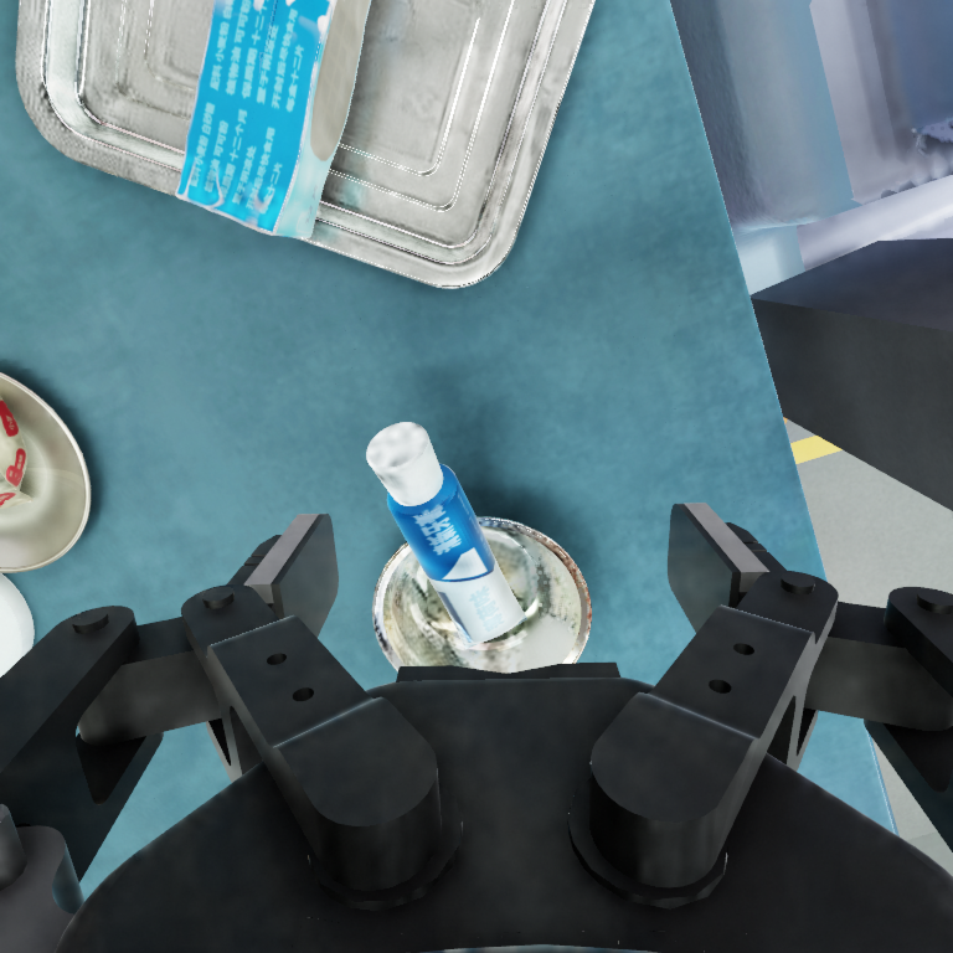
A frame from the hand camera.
The blue box at (252, 51) is the target. How far do I shift sideways and vertically to align? Use a full sentence.
Answer:
In its own frame, the gripper should go toward the blue box at (252, 51) by 9.8 cm left and 14.5 cm up.
Is pixel (211, 504) positioned less than 20 cm from the arm's fingertips? Return a boolean.
Answer:
False
gripper pushed 30 cm where it points... still short of the blue box at (252, 51)? Return a boolean.
Answer:
False
